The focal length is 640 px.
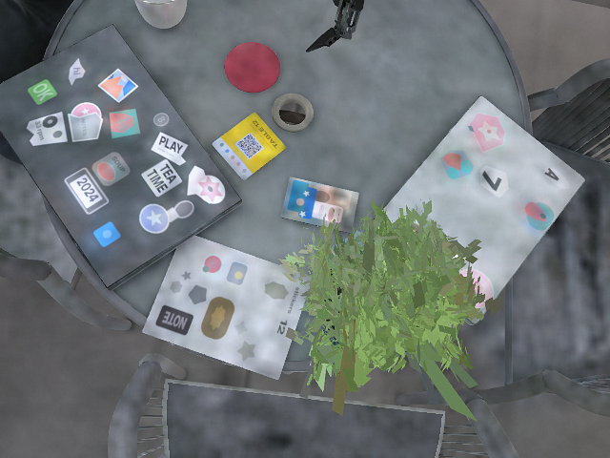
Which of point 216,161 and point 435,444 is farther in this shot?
point 435,444

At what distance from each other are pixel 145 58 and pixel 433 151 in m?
0.49

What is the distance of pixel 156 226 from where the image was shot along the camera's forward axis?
37.47 inches

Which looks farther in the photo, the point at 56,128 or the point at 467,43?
the point at 467,43

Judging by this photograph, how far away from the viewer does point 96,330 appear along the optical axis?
1.65 metres

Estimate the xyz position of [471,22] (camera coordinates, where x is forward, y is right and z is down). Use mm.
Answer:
(1131, 295, -365)

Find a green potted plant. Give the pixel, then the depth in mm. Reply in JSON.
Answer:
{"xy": [388, 274], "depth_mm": 809}

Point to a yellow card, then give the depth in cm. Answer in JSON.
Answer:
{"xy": [250, 152], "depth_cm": 102.4}

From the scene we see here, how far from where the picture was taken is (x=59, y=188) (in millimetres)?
947

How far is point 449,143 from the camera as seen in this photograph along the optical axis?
104.2 cm

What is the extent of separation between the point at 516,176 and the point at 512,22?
117.0cm

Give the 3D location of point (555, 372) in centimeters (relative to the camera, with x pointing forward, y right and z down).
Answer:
(111.0, 43.5, 24.9)

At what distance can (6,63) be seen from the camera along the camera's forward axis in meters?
1.07

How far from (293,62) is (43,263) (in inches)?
21.04

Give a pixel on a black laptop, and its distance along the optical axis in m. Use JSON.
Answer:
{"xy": [124, 162], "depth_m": 0.971}

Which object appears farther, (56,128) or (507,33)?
(507,33)

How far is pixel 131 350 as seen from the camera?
164.2 cm

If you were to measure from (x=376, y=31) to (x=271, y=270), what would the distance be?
0.46m

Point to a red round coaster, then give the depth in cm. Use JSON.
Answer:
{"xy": [243, 64], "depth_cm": 106.2}

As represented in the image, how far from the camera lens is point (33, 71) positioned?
99.0 centimetres

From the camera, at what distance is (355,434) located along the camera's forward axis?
123.5cm
